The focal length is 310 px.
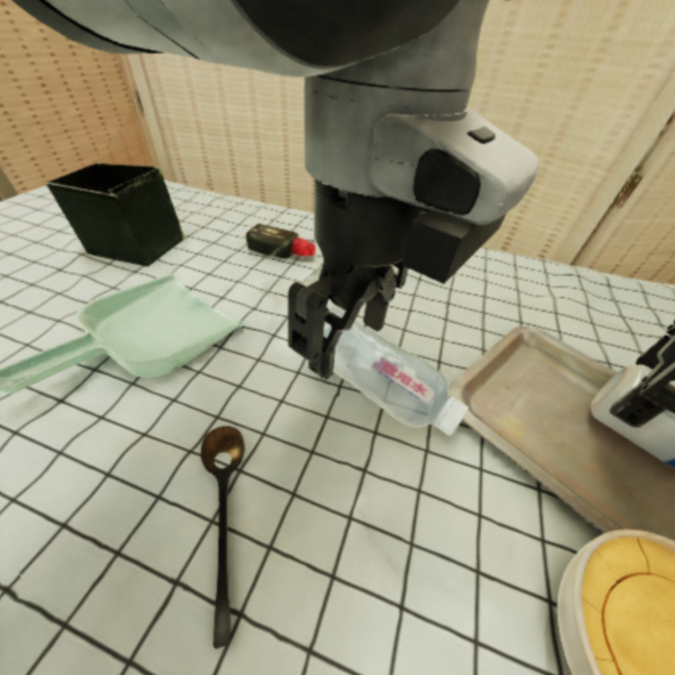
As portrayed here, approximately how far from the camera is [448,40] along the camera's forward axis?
0.128 meters

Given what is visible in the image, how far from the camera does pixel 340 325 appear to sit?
0.238 m

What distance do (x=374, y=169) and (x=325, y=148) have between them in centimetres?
3.0

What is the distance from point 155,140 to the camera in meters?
0.704

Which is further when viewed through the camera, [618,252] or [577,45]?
[618,252]

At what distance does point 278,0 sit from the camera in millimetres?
69

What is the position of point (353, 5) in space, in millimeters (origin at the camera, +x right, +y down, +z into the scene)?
(4, -79, 74)

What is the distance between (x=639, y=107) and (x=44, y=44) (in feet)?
4.195

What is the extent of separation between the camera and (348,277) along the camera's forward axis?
0.706 ft

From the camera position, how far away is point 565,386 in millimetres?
332

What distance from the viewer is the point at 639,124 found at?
1.387 feet

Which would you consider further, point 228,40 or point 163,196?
point 163,196

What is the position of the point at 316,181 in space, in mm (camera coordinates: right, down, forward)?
(-13, -96, 192)

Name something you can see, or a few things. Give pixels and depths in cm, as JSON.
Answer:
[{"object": "black box", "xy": [121, 220], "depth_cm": 39.2}, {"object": "translucent bottle", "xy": [413, 384], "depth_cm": 26.2}, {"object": "green dustpan", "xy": [147, 320], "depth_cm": 36.3}, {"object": "spoon", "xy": [220, 441], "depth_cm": 26.3}]

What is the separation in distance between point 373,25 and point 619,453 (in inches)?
14.51

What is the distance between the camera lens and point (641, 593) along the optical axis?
177mm

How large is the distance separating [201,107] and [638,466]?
2.992ft

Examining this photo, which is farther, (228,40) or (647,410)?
(647,410)
